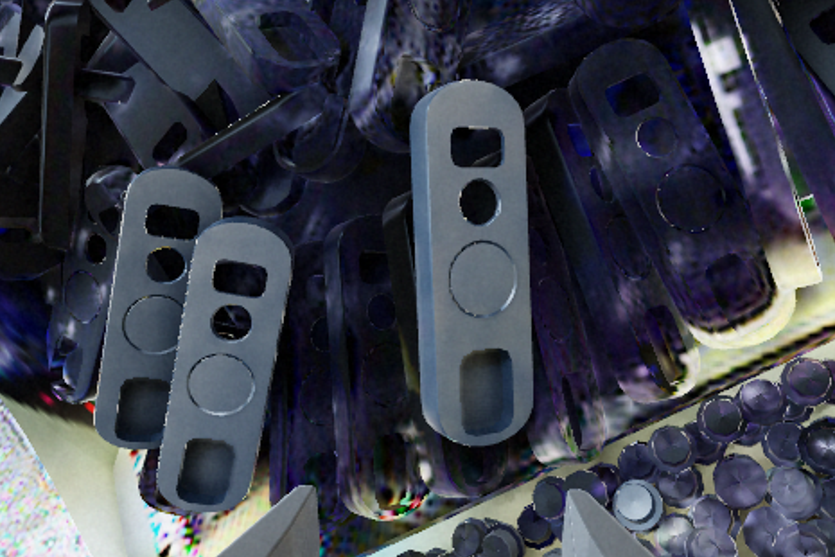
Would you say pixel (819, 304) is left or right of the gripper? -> Right
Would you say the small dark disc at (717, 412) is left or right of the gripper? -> Right
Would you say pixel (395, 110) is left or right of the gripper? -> Left
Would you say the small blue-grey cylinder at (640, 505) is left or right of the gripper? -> Right
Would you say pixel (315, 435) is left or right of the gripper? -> Left
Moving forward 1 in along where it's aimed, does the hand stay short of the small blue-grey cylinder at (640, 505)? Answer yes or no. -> Yes
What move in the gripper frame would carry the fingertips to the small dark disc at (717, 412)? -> Right: 2.8 in, down: 0.9 in, forward: 2.5 in
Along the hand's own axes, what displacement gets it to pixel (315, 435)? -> Left: 1.6 in, down: 1.8 in, forward: 3.4 in
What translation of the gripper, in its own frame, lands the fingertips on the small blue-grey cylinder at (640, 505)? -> Right: 2.0 in, down: 1.7 in, forward: 2.1 in
